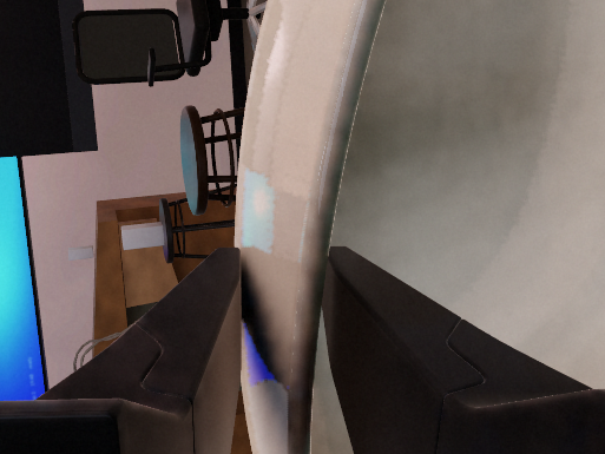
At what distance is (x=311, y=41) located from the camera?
0.248 ft

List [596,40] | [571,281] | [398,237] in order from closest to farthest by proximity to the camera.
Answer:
1. [398,237]
2. [596,40]
3. [571,281]

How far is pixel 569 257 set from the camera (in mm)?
240

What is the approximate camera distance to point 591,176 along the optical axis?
0.747 ft

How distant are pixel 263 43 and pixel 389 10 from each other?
5.7cm

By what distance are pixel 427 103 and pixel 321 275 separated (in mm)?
97

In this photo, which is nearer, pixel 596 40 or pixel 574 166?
pixel 596 40

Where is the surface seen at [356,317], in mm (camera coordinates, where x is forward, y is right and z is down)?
(88, 7, 12)

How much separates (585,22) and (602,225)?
0.087m

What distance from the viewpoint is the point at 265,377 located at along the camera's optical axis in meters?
0.097

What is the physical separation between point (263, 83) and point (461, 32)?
0.086m

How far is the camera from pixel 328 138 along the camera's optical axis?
71mm

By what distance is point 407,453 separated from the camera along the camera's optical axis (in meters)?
0.073

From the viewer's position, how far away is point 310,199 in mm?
74

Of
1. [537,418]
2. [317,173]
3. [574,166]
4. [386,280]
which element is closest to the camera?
[537,418]

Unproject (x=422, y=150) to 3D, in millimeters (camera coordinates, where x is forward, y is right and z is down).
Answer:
(168, 32, -21)

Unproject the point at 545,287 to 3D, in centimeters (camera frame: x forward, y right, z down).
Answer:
(23.8, 8.9, 2.2)

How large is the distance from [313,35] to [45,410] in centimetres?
5.5

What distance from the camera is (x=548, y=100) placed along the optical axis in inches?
7.65

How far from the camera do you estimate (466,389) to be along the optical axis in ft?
0.207

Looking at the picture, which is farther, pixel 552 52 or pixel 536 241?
pixel 536 241

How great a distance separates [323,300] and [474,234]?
101mm
